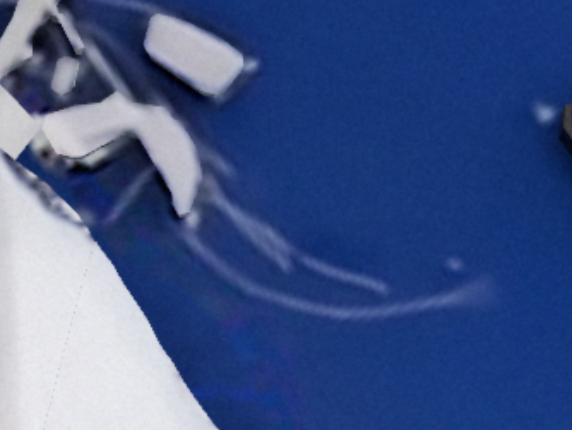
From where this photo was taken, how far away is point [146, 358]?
around 62.5 centimetres
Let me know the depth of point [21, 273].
around 61.6 centimetres
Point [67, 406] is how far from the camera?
around 61.6 centimetres
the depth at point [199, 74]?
around 69.3 centimetres
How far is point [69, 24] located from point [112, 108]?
around 2.2 centimetres
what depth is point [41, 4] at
around 69.5 centimetres
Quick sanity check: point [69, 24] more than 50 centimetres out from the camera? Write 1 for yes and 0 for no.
1
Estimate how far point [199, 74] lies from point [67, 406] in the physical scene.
around 10.8 centimetres
